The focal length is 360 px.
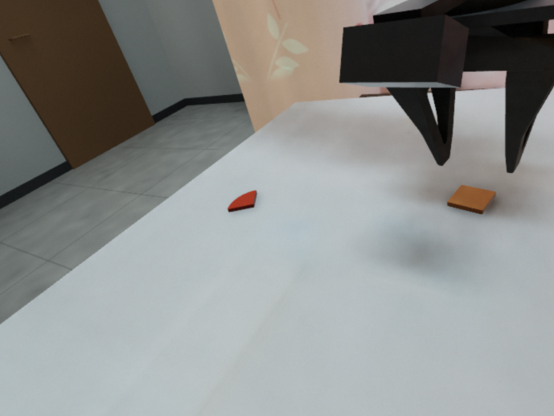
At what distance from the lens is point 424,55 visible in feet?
0.391

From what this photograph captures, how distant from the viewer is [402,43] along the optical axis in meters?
0.124

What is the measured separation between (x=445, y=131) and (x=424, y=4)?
5.09 inches

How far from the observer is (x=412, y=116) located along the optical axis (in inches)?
8.56

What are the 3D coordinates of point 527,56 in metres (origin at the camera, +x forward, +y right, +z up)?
(0.154, 0.117, 0.071)

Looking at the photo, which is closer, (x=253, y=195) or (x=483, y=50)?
(x=483, y=50)

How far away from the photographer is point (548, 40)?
0.500 ft

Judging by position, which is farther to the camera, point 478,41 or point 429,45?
point 478,41

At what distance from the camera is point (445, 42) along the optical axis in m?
0.116

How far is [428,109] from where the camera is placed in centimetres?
21.2

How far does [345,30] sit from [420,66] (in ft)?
0.123

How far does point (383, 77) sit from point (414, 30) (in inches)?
0.76

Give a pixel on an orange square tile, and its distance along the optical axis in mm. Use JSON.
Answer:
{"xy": [466, 199], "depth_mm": 250}

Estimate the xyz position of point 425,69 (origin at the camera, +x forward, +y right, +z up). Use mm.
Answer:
(120, 53, 49)

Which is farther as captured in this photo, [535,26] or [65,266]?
[65,266]

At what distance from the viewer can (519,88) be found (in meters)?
0.164

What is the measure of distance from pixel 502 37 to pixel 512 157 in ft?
0.246

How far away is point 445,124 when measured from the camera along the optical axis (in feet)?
0.780
